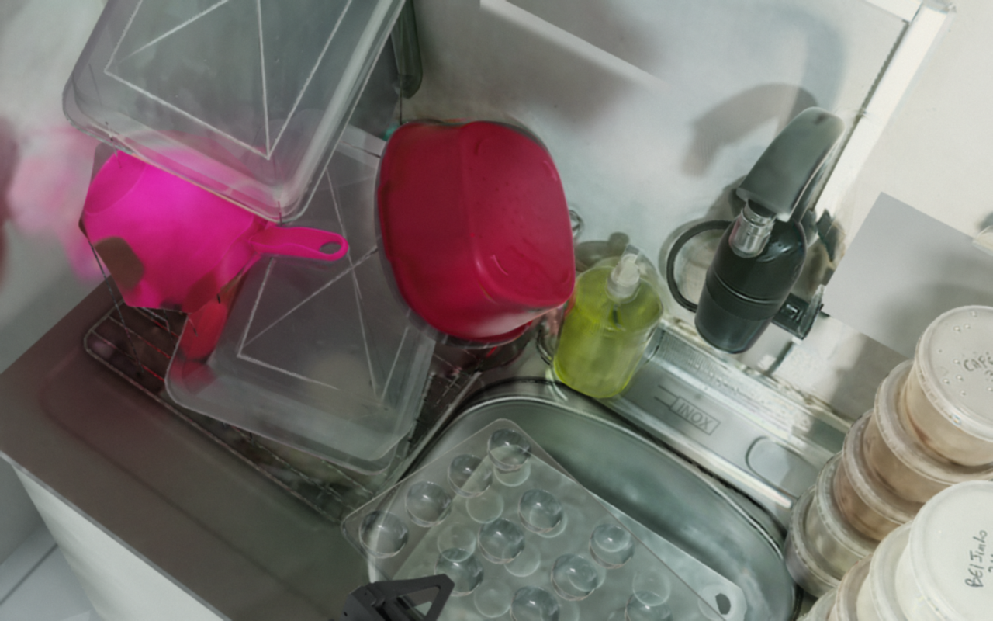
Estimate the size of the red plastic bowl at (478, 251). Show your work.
True span ≈ 21.2 cm
Opposite edges: (463, 122), (484, 348)
Span in the image = sqrt((484 - 463)^2 + (348 - 122)^2) = 227 px
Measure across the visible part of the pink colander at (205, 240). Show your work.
True span ≈ 10.9 cm
Opposite edges: (179, 311), (222, 198)
Span in the image = sqrt((222 - 179)^2 + (311 - 198)^2) = 121 px
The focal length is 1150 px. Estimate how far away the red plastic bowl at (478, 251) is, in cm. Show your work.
Distance from the camera = focal length * true span / span in the image = 1150 * 21.2 / 227 = 107.4 cm
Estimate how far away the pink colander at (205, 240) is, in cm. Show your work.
Distance from the camera = focal length * true span / span in the image = 1150 * 10.9 / 121 = 103.6 cm
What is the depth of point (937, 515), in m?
0.840
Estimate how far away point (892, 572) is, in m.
0.892
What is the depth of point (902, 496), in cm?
100.7
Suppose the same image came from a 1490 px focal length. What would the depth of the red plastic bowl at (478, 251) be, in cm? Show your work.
Distance from the camera = focal length * true span / span in the image = 1490 * 21.2 / 227 = 139.2 cm
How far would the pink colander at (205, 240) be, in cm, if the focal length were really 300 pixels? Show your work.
Distance from the camera = focal length * true span / span in the image = 300 * 10.9 / 121 = 27.0 cm
